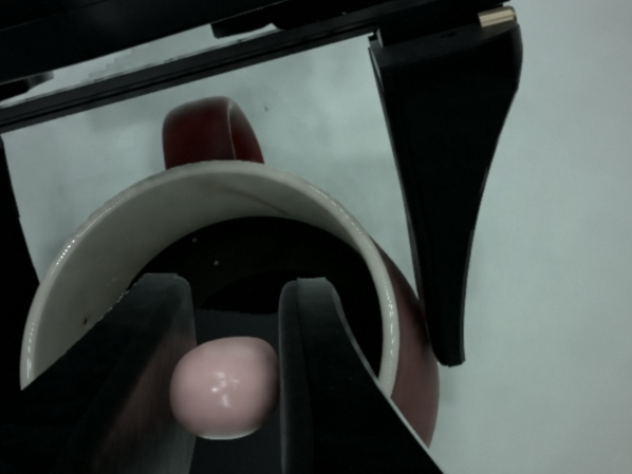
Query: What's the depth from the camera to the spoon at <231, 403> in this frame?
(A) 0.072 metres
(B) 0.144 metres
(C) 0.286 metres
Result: (A)
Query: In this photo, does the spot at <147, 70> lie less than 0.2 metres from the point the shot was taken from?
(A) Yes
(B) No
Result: (A)
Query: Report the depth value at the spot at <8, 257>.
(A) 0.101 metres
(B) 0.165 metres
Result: (B)
